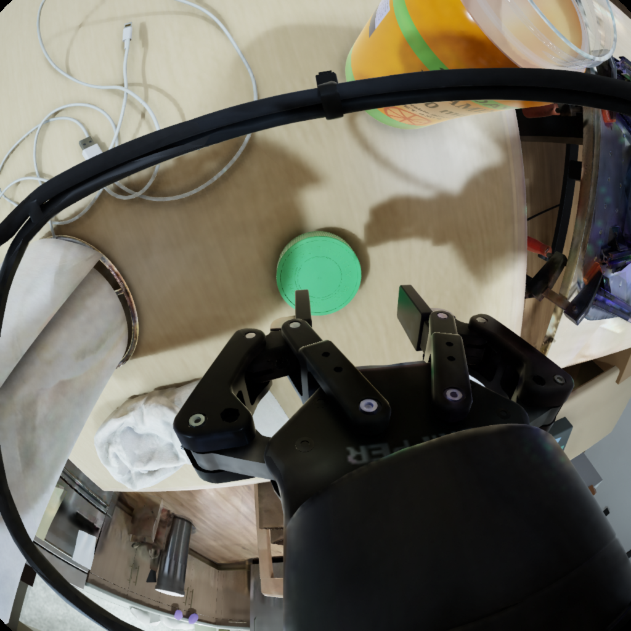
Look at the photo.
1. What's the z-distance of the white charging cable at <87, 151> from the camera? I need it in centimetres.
17.2 centimetres.
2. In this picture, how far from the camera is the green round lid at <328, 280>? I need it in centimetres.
24.4 centimetres.
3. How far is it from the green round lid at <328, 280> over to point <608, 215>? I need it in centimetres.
44.2 centimetres.
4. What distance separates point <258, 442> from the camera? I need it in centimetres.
8.2 centimetres.
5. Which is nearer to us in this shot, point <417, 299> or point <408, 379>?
Point <408, 379>.
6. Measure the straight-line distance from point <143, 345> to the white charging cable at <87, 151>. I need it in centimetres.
19.8 centimetres.
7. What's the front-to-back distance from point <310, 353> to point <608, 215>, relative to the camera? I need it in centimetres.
17.8 centimetres.
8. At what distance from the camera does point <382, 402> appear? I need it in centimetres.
7.9 centimetres.
